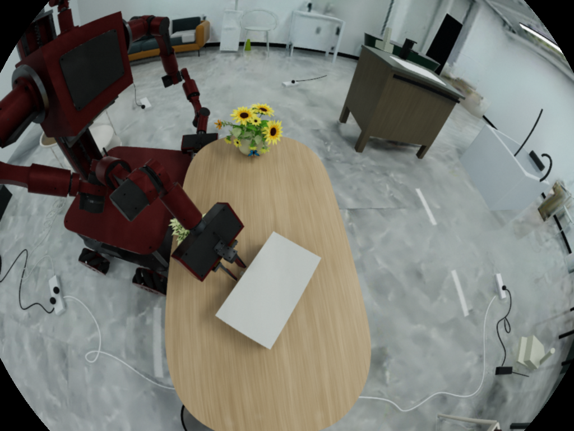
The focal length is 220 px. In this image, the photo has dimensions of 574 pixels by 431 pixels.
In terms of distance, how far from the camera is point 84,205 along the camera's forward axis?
42.7 centimetres

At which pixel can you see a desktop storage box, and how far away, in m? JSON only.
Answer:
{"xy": [261, 303], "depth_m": 0.445}

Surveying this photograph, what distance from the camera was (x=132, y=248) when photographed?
66.4 centimetres

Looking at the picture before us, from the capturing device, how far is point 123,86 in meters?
0.49

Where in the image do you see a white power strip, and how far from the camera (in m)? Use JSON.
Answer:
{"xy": [55, 279], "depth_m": 0.727}

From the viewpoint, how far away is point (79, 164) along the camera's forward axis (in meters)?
0.59

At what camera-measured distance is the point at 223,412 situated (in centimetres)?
35.2

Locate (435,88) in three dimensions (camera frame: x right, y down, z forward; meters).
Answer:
(1.085, -0.925, 1.172)

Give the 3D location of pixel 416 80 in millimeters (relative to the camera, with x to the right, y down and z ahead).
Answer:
(880, -914, 1119)

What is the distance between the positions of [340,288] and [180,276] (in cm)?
43.1

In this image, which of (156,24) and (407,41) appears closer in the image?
(156,24)

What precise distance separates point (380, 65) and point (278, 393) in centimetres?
173.8

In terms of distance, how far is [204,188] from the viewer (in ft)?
2.26

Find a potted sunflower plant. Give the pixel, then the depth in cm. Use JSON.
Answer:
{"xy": [259, 138], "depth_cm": 71.2}

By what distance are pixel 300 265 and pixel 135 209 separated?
1.203 ft

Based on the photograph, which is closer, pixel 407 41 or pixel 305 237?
pixel 305 237

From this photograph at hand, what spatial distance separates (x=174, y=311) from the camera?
47.0 centimetres

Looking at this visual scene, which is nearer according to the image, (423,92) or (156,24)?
(156,24)

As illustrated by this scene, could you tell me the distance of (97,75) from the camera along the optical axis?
1.186ft

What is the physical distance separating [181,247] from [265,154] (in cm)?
52.3
